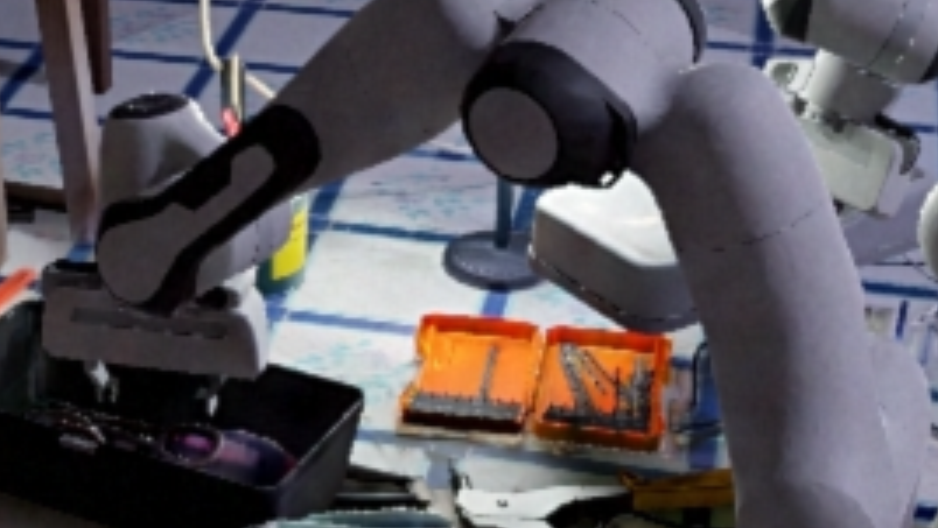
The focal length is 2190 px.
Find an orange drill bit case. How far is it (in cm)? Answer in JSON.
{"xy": [442, 382], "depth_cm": 230.1}
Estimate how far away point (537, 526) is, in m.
2.031
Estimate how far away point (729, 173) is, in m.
1.435
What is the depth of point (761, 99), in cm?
143.7
